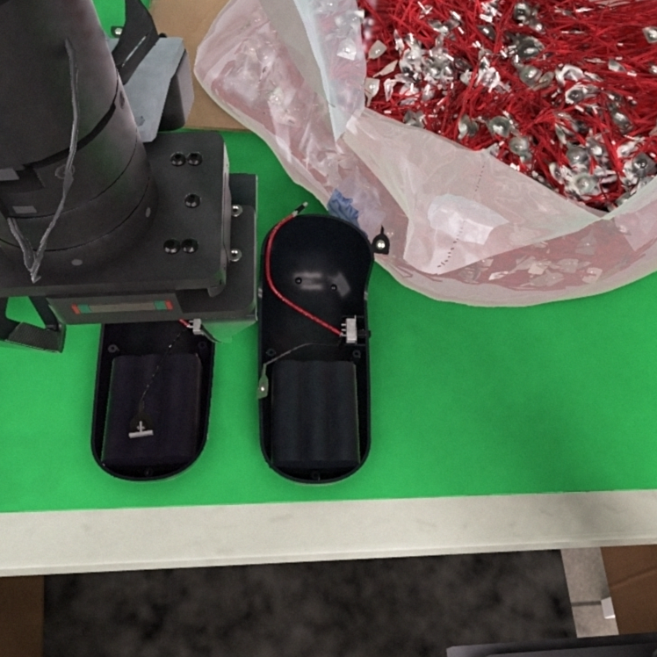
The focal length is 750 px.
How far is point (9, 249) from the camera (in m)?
0.241
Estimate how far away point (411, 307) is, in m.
0.438
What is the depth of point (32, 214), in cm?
21.9
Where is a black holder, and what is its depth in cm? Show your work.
Location: (306, 257)
Edge pixels: (312, 485), (317, 213)
Size in pixels = √((317 - 312)² + (485 - 213)²) = 272 px
Physical size ≈ 14.2 cm
Depth = focal length · physical size / size in pixels = 750 · 14.2 / 272 = 39.2 cm
